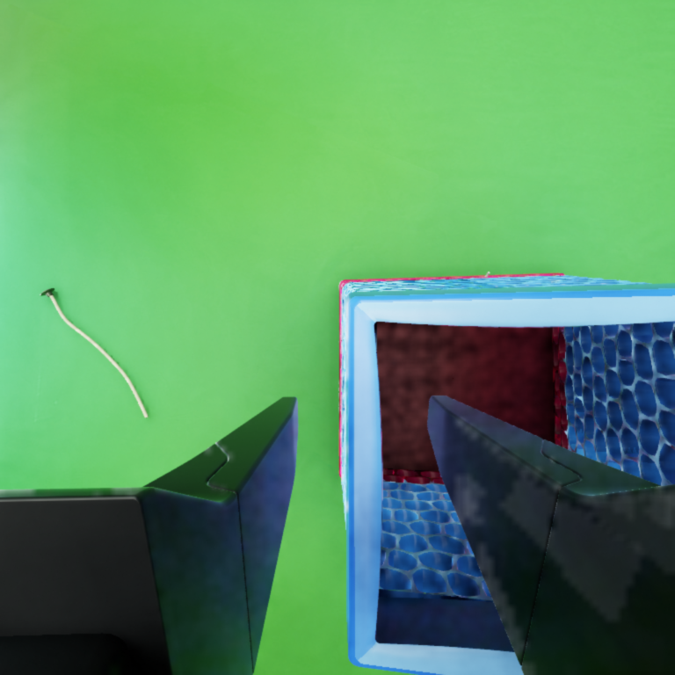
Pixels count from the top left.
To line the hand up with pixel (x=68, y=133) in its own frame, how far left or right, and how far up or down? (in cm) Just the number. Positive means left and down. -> [20.6, -11.6]
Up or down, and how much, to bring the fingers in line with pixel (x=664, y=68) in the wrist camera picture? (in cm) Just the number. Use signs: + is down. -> -13.8
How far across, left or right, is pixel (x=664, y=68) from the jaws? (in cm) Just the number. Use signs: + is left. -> -19.3
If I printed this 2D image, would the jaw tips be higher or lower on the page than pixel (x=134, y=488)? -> higher
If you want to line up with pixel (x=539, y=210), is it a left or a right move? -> right
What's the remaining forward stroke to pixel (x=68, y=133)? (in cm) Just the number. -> 23.5
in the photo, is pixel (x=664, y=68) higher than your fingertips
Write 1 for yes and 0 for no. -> 1
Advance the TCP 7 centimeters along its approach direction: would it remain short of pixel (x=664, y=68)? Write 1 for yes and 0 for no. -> 1
